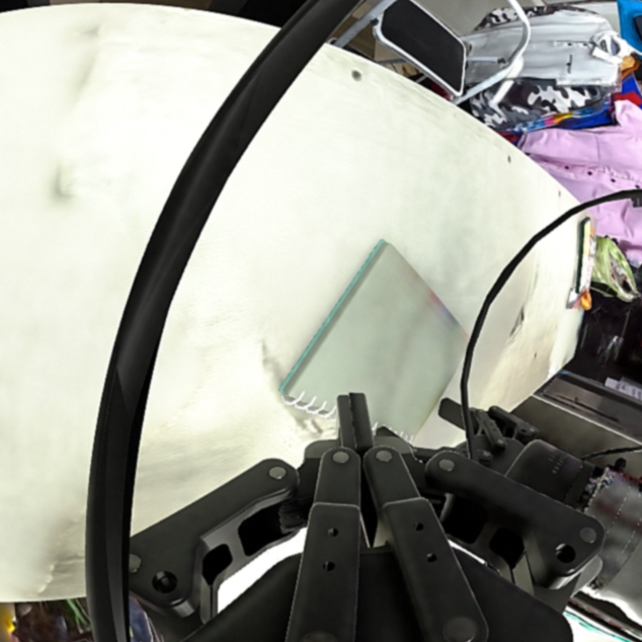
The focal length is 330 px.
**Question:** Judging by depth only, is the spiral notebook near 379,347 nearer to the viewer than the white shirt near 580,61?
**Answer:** yep

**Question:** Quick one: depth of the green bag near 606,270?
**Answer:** 67.9 centimetres

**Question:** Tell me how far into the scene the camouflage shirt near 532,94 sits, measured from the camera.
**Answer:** 72.2 centimetres

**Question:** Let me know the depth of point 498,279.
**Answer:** 18.6 centimetres

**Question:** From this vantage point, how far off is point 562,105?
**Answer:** 66.2 centimetres

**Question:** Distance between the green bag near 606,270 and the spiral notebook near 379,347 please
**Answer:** 89.9 centimetres

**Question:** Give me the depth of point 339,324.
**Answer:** 21.3 centimetres

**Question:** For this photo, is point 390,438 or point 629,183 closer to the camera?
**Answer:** point 390,438

